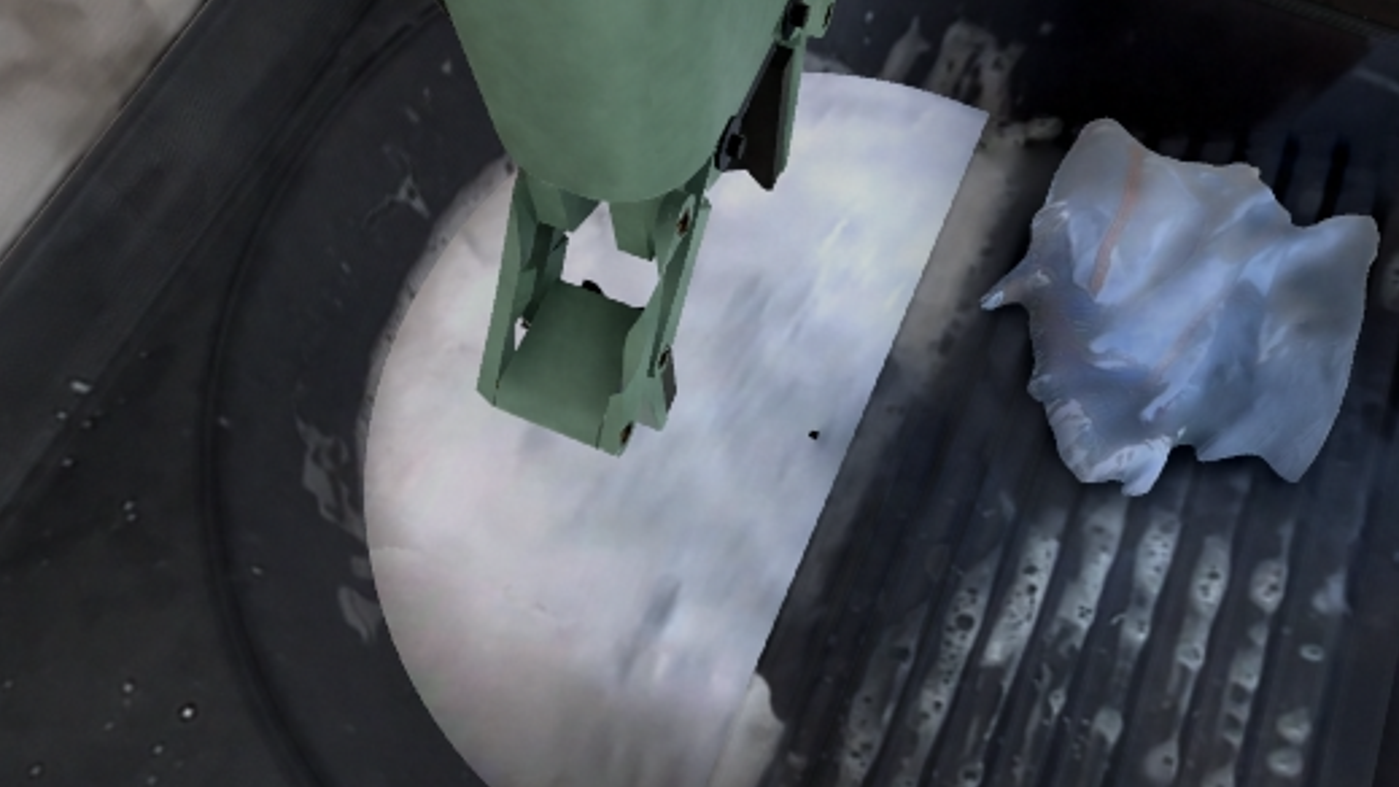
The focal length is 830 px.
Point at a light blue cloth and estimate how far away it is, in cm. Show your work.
Location: (1122, 262)
Edges: (1118, 479), (1222, 167)
Size in the image = √((1222 - 1118)² + (479 - 167)²) = 329 px
Actual size ≈ 14.6 cm
Depth = focal length × actual size / size in the image = 830 × 14.6 / 329 = 36.8 cm
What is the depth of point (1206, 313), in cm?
35.0
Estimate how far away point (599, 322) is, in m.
0.178
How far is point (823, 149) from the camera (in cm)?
44.7
